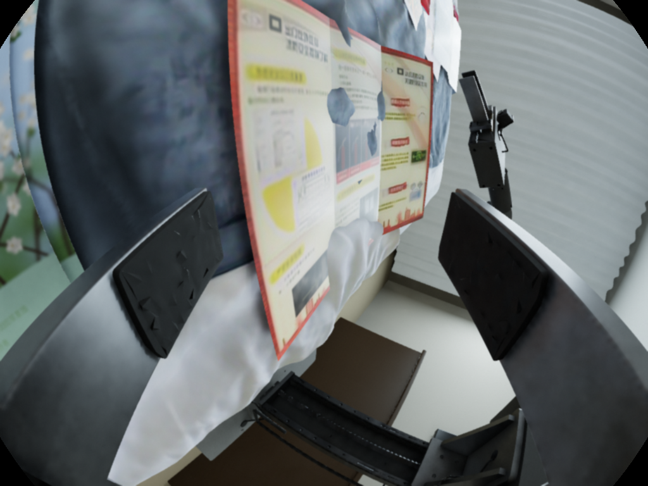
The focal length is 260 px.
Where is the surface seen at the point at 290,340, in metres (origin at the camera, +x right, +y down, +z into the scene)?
(-0.023, 0.066, 0.167)

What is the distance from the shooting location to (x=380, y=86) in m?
0.21

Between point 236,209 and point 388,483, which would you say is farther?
point 388,483

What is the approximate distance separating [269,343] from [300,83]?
0.562 ft

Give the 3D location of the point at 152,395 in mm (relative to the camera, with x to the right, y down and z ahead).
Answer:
(-104, 92, 114)

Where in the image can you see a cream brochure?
(280,188)

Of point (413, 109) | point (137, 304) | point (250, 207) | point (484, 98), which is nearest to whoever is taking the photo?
point (137, 304)

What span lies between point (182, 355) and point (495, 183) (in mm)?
451

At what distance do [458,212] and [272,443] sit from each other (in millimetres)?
1512

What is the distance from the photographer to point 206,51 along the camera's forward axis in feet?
0.28

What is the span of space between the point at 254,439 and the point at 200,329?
1.42 meters

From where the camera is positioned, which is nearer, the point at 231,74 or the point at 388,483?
the point at 231,74

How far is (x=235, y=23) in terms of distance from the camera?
70mm

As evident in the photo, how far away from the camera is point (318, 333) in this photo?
22.4cm

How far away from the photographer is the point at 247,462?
0.96m

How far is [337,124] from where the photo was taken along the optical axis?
170mm

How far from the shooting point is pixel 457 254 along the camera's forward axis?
2.63 inches

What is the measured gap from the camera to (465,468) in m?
0.37
